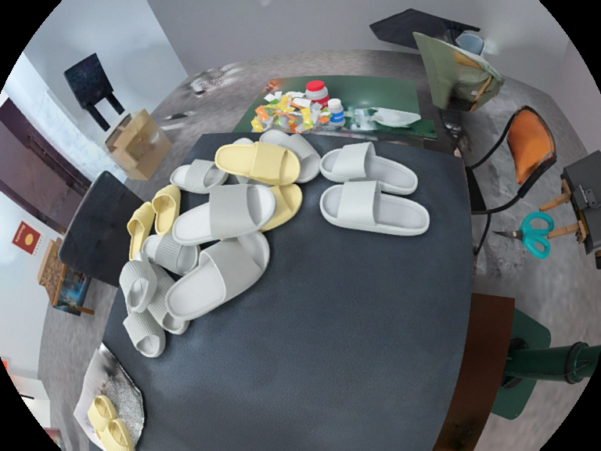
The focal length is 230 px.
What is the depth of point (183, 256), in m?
0.54
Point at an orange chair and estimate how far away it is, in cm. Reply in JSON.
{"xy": [530, 129], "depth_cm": 54.6}
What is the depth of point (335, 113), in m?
0.79
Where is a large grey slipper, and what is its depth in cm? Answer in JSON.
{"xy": [206, 284], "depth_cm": 47.0}
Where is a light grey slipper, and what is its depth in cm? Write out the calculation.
Location: (388, 219)
Endpoints: (372, 231), (378, 183)
Apparent size = sqrt((378 - 372)^2 + (231 - 183)^2) = 48 px
Actual size: about 10.6 cm
Depth = focal length * actual size / apparent size = 230 * 10.6 / 48 = 50.8 cm
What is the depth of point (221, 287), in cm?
47.0
